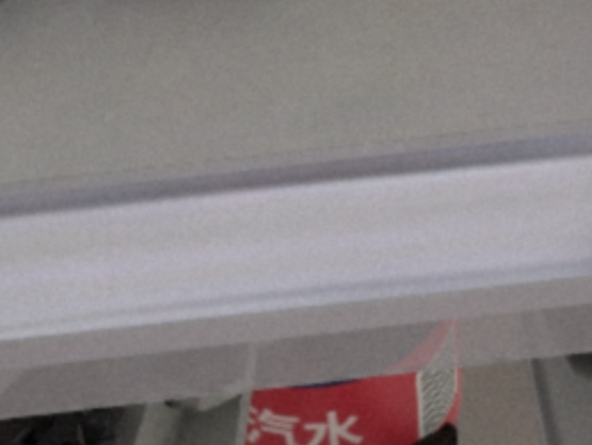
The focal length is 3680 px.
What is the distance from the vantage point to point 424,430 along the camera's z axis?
42.27 inches

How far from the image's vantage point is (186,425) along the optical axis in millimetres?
1005

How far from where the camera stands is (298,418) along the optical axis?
41.17 inches

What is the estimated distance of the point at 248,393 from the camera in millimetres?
1000

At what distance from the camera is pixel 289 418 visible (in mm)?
1046

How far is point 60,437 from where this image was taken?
41.00 inches

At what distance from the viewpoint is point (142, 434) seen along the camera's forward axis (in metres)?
0.987

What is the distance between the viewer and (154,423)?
992mm

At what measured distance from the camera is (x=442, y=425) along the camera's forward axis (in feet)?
3.556
